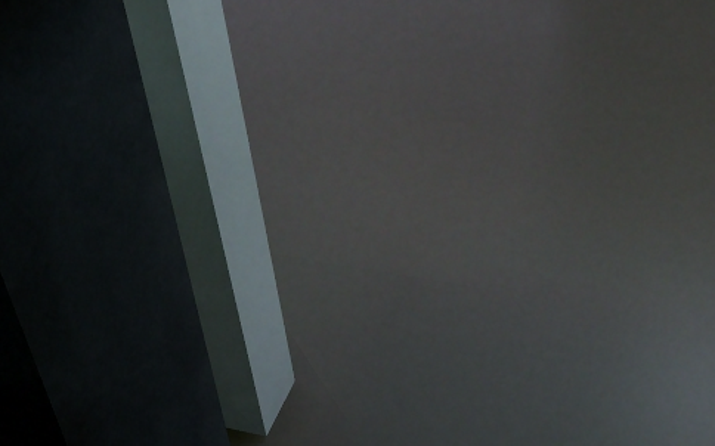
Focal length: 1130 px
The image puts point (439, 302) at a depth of one hundred sixty-three centimetres.
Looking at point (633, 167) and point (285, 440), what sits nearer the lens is point (285, 440).
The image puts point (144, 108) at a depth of sixty centimetres.
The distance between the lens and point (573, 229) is one hundred seventy-three centimetres.
